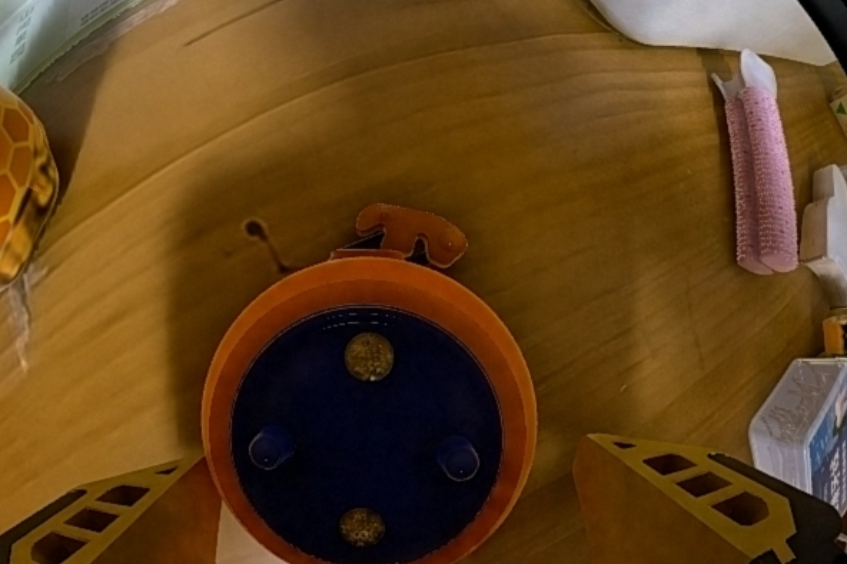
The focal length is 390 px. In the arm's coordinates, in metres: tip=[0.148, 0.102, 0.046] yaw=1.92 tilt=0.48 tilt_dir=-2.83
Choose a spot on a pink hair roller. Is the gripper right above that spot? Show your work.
Pink hair roller: at (753, 113)
Where the gripper would land: (394, 446)
Offset right in the picture ~ 0.159 m
Offset up in the picture ~ 0.120 m
Picture right, in the arm's axes = (cos(yaw), sin(yaw)) = (cos(1.92), sin(1.92)) = (-0.342, 0.940)
Picture up, in the arm's axes = (-sin(yaw), cos(yaw)) = (-0.940, -0.342)
Move = offset right * picture right + offset up * picture up = 0.159 * (-0.342, 0.940) + 0.120 * (-0.940, -0.342) = (-0.167, 0.108) m
Target = tip + move = (0.148, 0.102) + (-0.167, 0.108) = (-0.019, 0.210) m
Length of the move = sqrt((-0.167)**2 + 0.108**2) = 0.199 m
Lined up (within 0.02 m)? 0.199 >= 0.02, so no
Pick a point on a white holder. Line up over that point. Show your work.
White holder: at (821, 238)
Where the gripper would land: (394, 446)
Offset right in the picture ~ 0.217 m
Offset up in the picture ~ 0.071 m
Picture right, in the arm's axes = (cos(yaw), sin(yaw)) = (cos(1.92), sin(1.92)) = (-0.342, 0.940)
Picture up, in the arm's axes = (-sin(yaw), cos(yaw)) = (-0.940, -0.342)
Move = offset right * picture right + offset up * picture up = 0.217 * (-0.342, 0.940) + 0.071 * (-0.940, -0.342) = (-0.141, 0.180) m
Target = tip + move = (0.148, 0.102) + (-0.141, 0.180) = (0.007, 0.282) m
Length of the move = sqrt((-0.141)**2 + 0.180**2) = 0.229 m
Lined up already (within 0.02 m)? 0.229 >= 0.02, so no
